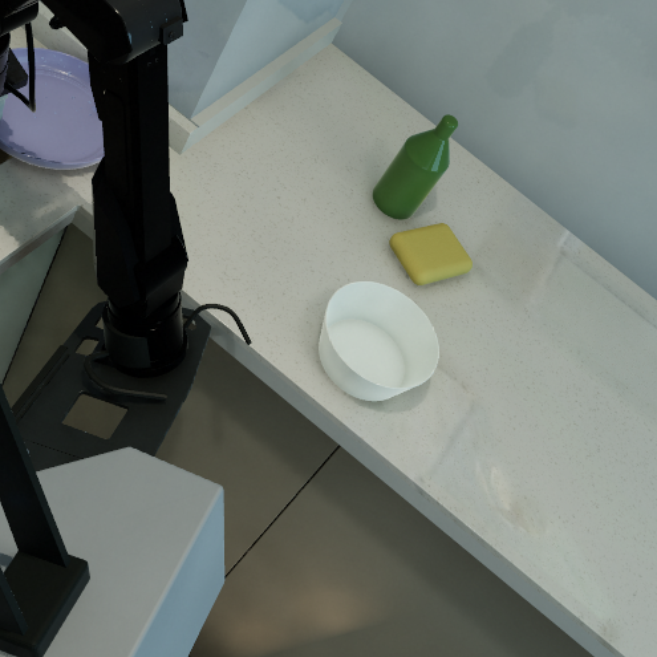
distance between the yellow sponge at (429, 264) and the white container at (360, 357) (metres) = 0.2
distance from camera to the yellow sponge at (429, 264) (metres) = 1.5
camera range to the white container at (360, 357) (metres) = 1.4
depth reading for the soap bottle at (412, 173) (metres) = 1.5
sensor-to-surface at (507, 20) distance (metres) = 1.5
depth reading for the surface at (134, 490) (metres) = 1.1
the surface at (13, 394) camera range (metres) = 1.7
